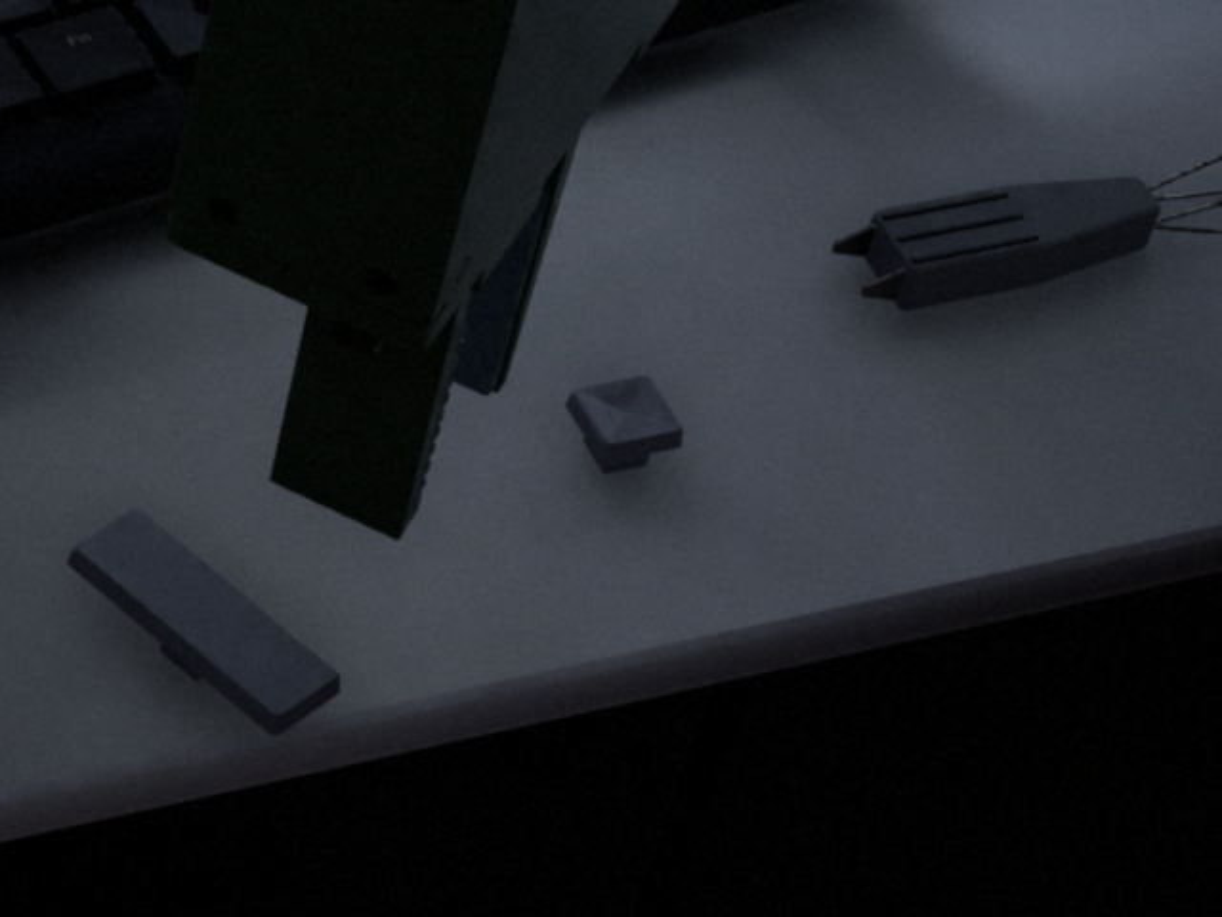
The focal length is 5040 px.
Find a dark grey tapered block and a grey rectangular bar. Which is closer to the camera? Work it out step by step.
Dark grey tapered block: at (1026, 226), depth ~ 95.8 cm
Grey rectangular bar: at (119, 562), depth ~ 85.1 cm
Comparison: 85.1 < 95.8
Closer to the camera: grey rectangular bar
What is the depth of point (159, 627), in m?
0.844
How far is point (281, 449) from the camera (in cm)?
83.0
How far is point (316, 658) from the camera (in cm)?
84.5
